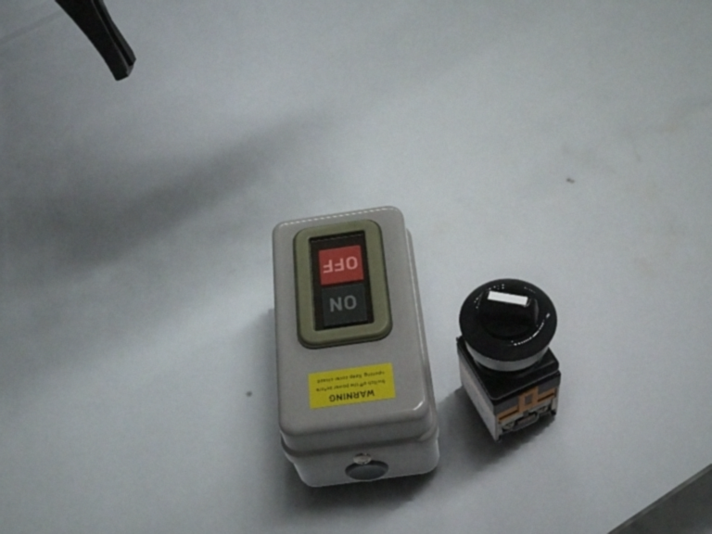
* **the grey switch box at [351, 349] z-depth:** 336mm
* **depth at the black rotary knob switch at [496, 342]:** 316mm
* **the spot at pixel [54, 38] ↔ the grey switch box at [351, 349] distance:** 311mm
* **more distant of the spot at pixel [54, 38] / the spot at pixel [531, 115]:** the spot at pixel [54, 38]
* **the spot at pixel [607, 482] camera depth:** 351mm
* **the spot at pixel [339, 63] range from camera:** 497mm
* **straight-line distance the black rotary knob switch at [496, 342] to the spot at pixel [607, 482]:** 80mm
